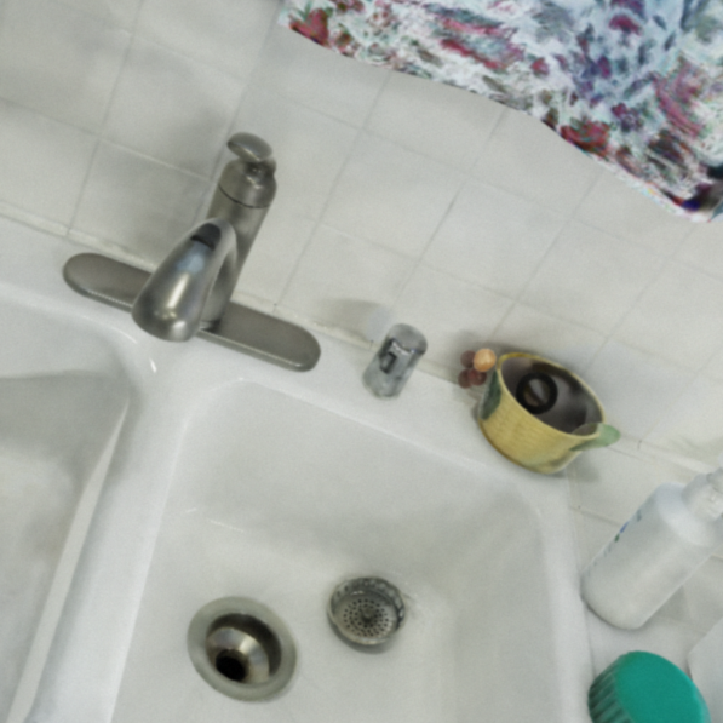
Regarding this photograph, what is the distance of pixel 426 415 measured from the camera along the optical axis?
3.632 ft

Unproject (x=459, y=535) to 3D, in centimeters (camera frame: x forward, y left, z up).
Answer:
(115.0, -10.4, -18.6)

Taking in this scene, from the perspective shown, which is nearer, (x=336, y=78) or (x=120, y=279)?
(x=336, y=78)

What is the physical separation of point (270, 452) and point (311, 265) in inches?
7.62

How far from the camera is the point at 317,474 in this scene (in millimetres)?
1110

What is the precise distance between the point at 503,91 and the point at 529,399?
0.331 meters

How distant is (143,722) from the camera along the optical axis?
95.3 centimetres

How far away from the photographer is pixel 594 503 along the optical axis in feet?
3.663

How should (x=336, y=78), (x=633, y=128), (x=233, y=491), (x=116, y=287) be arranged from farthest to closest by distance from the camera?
1. (x=233, y=491)
2. (x=116, y=287)
3. (x=336, y=78)
4. (x=633, y=128)

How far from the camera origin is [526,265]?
3.544 feet

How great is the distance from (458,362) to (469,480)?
132 mm

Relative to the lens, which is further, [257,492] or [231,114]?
[257,492]

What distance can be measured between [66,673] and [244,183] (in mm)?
429

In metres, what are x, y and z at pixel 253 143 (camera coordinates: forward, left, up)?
(0.856, 0.086, 0.174)

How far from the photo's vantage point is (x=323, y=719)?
1.034 metres

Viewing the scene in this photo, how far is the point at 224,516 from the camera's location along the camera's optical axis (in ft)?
3.751

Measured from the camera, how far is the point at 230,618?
1.084 metres
